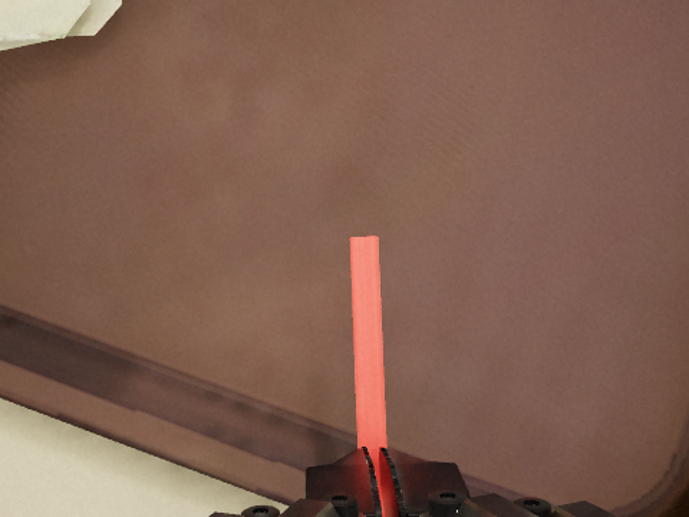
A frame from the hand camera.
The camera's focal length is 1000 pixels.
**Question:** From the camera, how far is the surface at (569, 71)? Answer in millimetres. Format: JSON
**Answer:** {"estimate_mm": 312}

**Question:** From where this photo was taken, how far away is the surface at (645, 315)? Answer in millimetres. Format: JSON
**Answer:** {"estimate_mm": 297}

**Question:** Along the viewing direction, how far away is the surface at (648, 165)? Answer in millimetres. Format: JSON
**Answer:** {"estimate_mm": 306}

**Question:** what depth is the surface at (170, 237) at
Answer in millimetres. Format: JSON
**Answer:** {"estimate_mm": 300}

